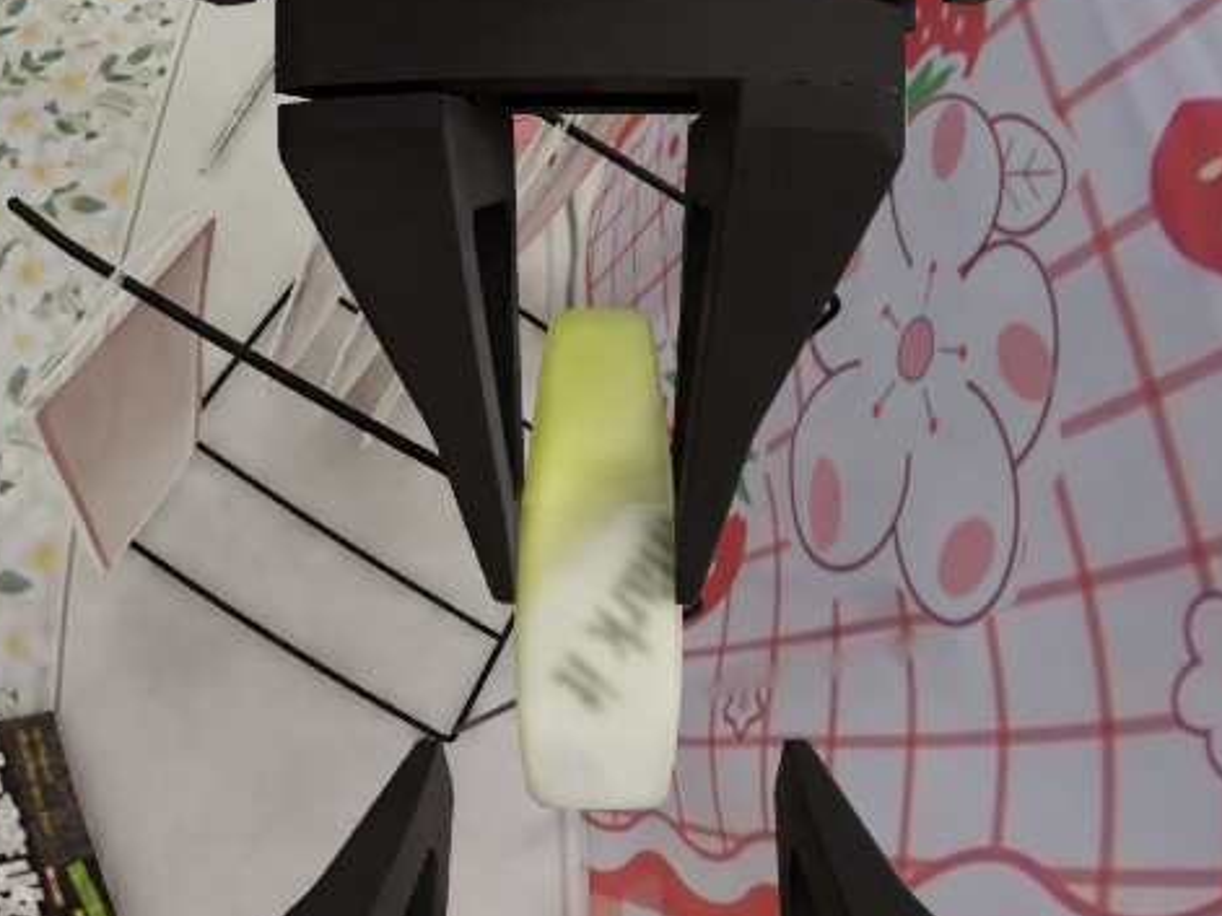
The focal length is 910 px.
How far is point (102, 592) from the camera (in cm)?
40.3
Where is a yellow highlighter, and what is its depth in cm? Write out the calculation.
Location: (579, 616)
Endpoints: (514, 656), (681, 656)
Span in the image = 681 - 514 = 167 px
True span ≈ 2.5 cm
Distance = focal length × true span / span in the image = 910 × 2.5 / 167 = 13.6 cm
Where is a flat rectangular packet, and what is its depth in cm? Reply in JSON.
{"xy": [143, 432], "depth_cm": 30.2}
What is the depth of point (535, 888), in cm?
44.2
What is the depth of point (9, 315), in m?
0.428
